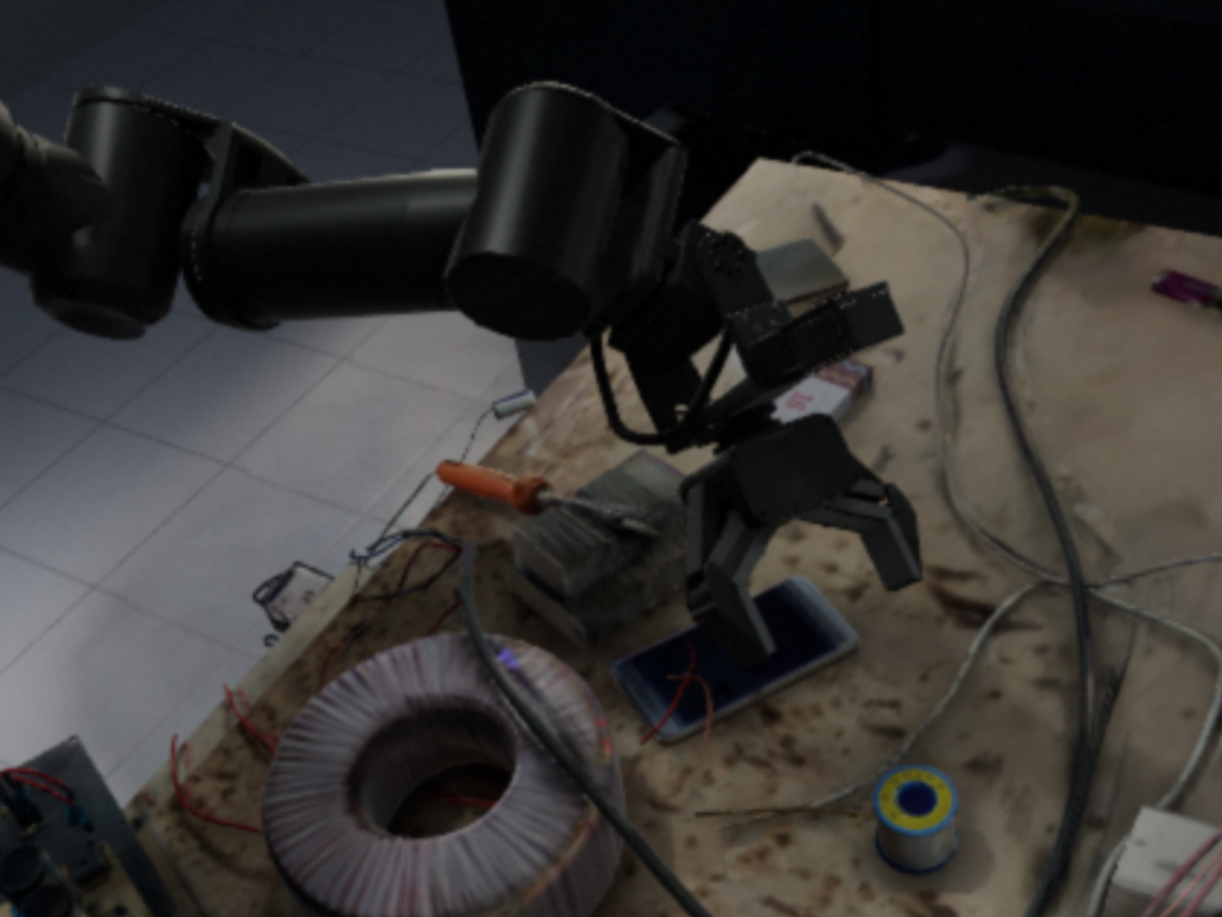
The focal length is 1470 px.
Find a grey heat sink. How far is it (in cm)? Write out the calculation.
Position in the image: (551, 563)
Opposite edges: (573, 494), (648, 611)
Span in pixels = sqrt((648 - 573)^2 + (611 - 494)^2) = 139 px
Real span: about 9.9 cm
Depth = focal length * real span / span in pixels = 1470 * 9.9 / 139 = 104.7 cm
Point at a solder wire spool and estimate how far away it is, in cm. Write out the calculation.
Position in the image: (929, 816)
Opposite edges: (916, 766), (916, 876)
Span in pixels = 876 - 766 = 110 px
Real span: about 6.4 cm
Depth = focal length * real span / span in pixels = 1470 * 6.4 / 110 = 85.5 cm
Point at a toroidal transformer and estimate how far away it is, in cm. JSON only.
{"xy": [516, 883], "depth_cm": 79.0}
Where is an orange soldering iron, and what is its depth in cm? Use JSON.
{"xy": [455, 473], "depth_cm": 110.9}
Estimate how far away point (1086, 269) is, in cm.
121.8
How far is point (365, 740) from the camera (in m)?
0.867
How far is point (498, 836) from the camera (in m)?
0.809
